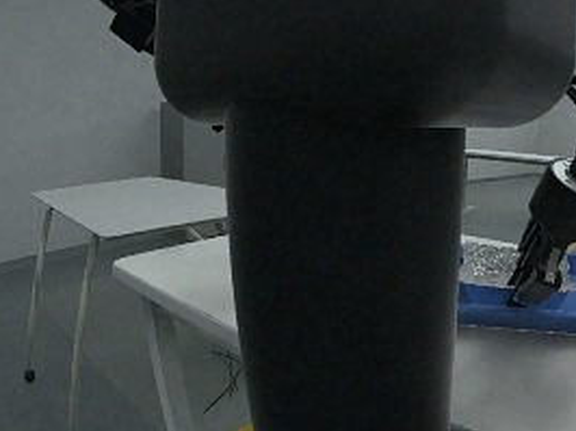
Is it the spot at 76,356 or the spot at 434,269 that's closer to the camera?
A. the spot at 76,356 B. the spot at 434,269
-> B.
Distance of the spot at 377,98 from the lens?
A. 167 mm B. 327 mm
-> A.
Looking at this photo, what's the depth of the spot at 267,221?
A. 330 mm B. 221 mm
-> B.
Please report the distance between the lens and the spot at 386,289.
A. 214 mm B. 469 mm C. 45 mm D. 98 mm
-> A.
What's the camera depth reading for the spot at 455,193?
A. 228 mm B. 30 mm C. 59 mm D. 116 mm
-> A.
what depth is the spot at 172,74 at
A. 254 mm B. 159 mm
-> A.
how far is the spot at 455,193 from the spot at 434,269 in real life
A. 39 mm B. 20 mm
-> A.
